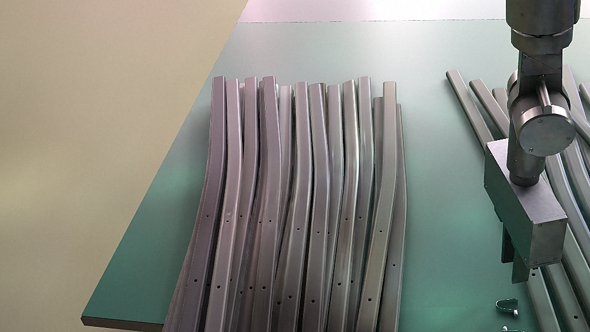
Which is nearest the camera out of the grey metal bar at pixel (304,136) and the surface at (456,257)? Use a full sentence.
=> Of the grey metal bar at pixel (304,136) and the surface at (456,257), nearest the camera position is the surface at (456,257).
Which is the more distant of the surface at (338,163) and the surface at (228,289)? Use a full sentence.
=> Looking at the surface at (338,163) and the surface at (228,289), the one further back is the surface at (338,163).
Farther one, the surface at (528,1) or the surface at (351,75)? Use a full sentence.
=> Of the two, the surface at (528,1) and the surface at (351,75), the farther is the surface at (351,75).
